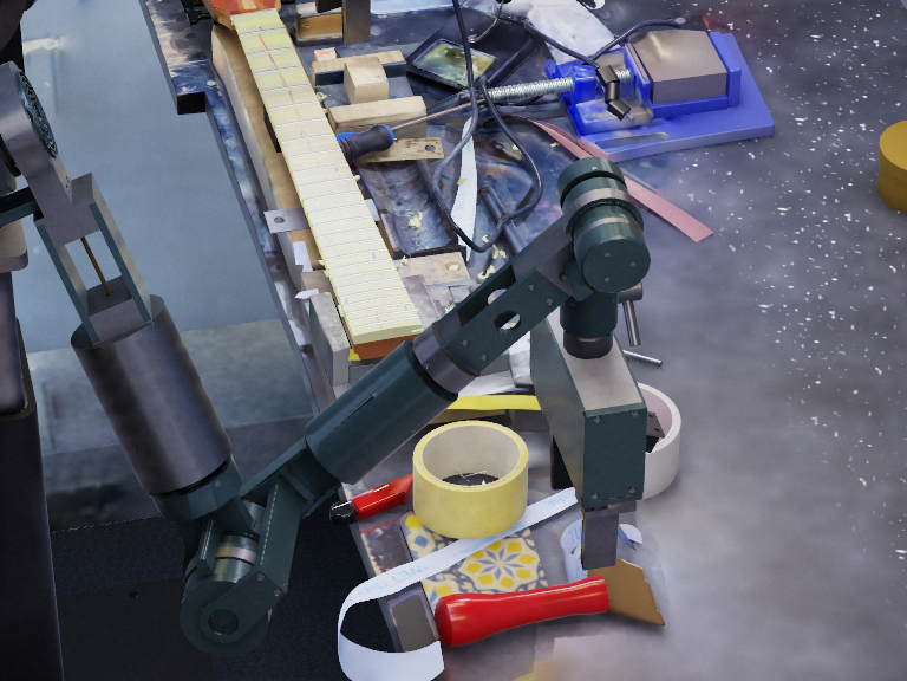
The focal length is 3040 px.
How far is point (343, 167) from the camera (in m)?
2.569
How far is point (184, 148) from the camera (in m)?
3.488
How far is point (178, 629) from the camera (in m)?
3.059
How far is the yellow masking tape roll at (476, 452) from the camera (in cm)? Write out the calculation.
Real size ~ 8.9 cm
Opposite edges: (413, 480), (527, 480)
Apparent size = 527 - 413 = 114 px
Depth = focal length * real size / apparent size = 3040 * 8.9 / 114 = 237.3 cm
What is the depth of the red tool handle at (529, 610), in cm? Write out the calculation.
Real size ~ 13.3 cm
Opposite edges: (436, 622), (609, 600)
Apparent size = sqrt((609 - 436)**2 + (622 - 600)**2) = 174 px
Depth = focal length * real size / apparent size = 3040 * 13.3 / 174 = 232.4 cm
